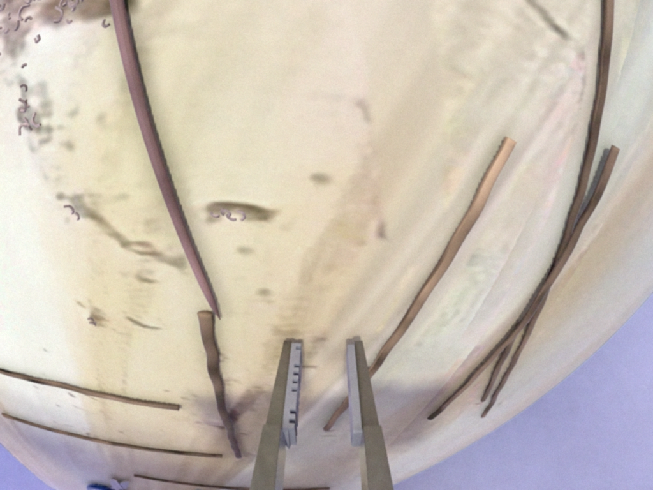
The long thin wooden stick at (207, 455) or the surface at (544, 410): which one is nearer the fingertips?
the long thin wooden stick at (207, 455)
Test item: indicate whether the surface at (588, 379) is located left or right of the gripper.
right
Point the gripper at the surface at (588, 379): going by the camera picture, up or down?
down
